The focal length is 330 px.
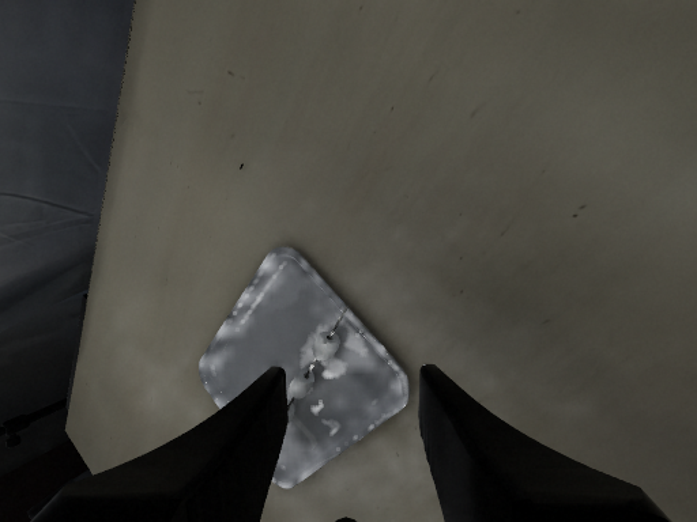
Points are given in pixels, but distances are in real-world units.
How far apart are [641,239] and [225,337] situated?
1.317ft

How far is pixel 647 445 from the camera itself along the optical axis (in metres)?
0.22

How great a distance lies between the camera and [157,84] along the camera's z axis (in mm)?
389

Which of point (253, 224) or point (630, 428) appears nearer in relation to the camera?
point (630, 428)

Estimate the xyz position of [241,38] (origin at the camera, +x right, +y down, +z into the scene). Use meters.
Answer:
(-0.102, -0.213, 0.315)

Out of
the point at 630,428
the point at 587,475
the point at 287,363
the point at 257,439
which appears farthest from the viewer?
the point at 287,363

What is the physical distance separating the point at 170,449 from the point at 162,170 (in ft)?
1.40

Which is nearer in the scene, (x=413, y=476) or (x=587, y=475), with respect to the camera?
(x=587, y=475)

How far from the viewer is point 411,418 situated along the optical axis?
30.3 cm

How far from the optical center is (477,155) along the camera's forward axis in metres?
0.23

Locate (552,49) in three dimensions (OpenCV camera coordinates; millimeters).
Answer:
(124, -129, 201)

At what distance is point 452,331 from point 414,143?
152 mm

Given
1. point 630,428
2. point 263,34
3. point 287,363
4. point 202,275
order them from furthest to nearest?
point 202,275, point 287,363, point 263,34, point 630,428

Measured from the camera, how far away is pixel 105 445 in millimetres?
693

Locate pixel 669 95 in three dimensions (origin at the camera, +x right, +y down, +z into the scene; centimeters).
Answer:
(17.5, -9.0, 18.0)

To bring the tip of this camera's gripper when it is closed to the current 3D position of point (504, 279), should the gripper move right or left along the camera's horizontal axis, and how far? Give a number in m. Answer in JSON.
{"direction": "right", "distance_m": 0.112}

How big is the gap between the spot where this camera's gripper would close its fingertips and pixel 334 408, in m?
0.25

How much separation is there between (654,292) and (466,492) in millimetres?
209

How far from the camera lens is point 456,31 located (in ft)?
0.74

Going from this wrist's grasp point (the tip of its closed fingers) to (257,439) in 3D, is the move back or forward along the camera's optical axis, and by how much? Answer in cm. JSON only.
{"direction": "back", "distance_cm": 3.3}

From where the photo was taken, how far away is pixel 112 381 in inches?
24.17

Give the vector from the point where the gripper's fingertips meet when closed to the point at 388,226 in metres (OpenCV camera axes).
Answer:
(0.033, -0.075, 0.160)

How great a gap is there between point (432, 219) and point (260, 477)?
21.2 centimetres

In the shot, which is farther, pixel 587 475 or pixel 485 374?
pixel 485 374

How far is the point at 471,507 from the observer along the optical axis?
65mm

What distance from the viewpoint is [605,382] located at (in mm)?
222

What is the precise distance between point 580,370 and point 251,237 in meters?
0.32
